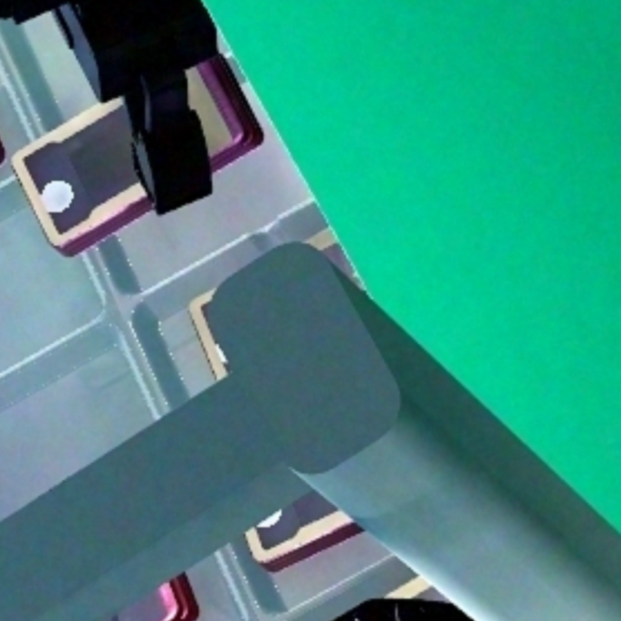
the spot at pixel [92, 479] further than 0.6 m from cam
yes

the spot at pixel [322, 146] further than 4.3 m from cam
no

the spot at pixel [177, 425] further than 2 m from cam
no

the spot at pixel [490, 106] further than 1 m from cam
yes

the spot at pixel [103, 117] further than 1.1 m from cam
yes

